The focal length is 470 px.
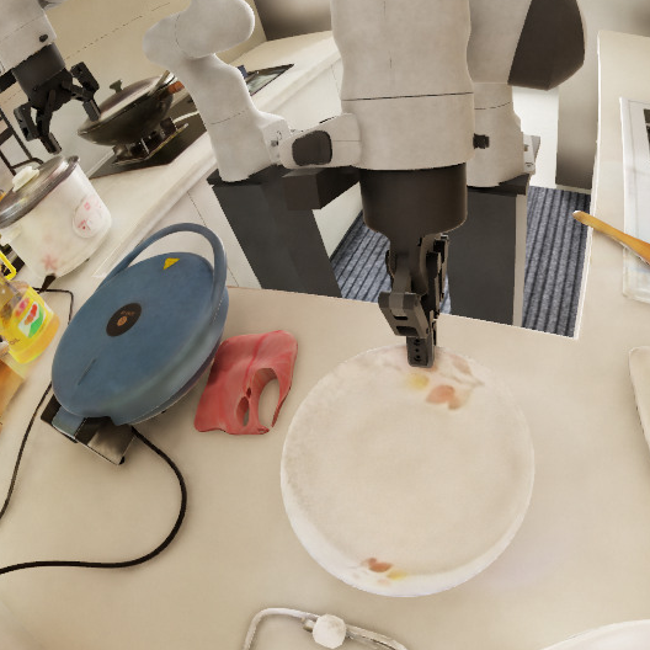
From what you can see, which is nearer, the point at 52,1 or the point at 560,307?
the point at 52,1

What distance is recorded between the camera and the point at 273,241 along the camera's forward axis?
3.644 feet

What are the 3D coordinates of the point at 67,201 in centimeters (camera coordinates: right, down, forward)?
(-55.3, -28.4, 90.6)

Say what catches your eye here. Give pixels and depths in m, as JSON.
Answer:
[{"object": "white floral dish", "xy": [461, 462], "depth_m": 0.375}, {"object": "blue round electric griddle", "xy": [158, 321], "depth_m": 0.604}, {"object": "red cloth", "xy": [227, 392], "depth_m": 0.577}]

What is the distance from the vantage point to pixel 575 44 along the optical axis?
0.896 ft

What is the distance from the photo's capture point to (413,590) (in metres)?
0.31

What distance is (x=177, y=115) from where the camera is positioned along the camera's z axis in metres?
1.56

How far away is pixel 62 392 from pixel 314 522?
0.42 m

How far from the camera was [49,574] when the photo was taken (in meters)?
0.51

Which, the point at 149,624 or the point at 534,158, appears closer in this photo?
the point at 149,624

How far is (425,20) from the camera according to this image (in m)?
0.23

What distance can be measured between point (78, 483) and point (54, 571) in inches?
5.17

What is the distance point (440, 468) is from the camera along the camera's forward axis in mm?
378

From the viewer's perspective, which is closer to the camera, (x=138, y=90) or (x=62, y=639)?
(x=62, y=639)

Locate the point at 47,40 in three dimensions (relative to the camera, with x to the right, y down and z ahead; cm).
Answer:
(-40.4, -42.5, 52.8)

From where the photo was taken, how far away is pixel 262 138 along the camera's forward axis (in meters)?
0.95

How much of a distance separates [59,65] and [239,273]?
35.95 inches

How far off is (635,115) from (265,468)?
1.08m
